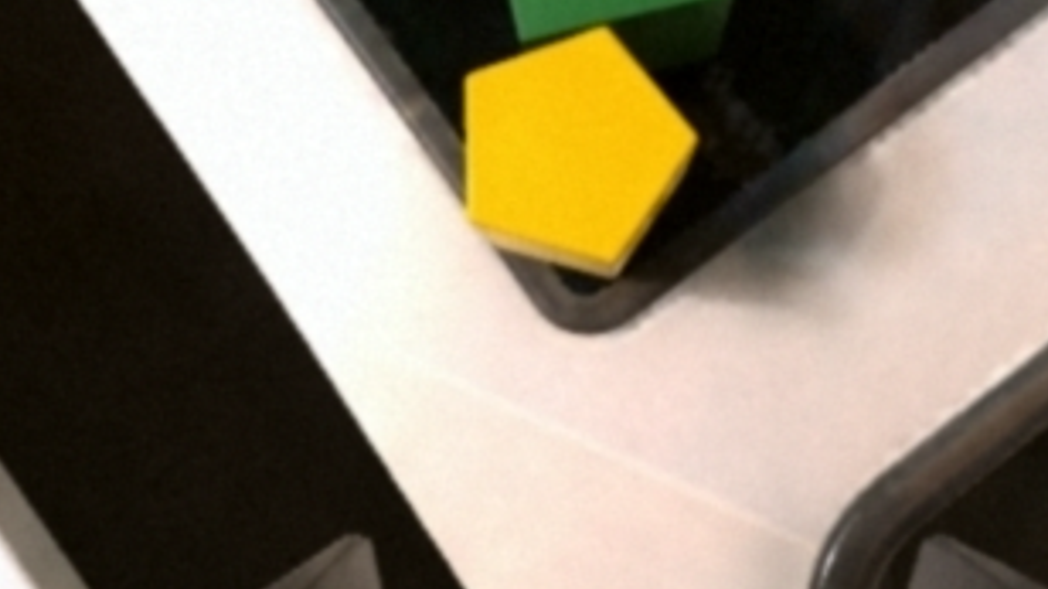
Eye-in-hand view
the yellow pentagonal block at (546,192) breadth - 39 millimeters
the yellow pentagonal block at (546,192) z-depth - 161 millimeters
